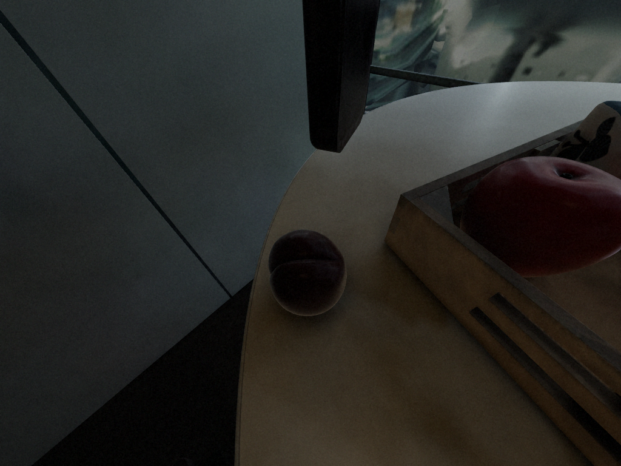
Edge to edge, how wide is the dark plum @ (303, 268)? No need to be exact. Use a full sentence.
Width-wise, the dark plum @ (303, 268) comes in at 5 centimeters.
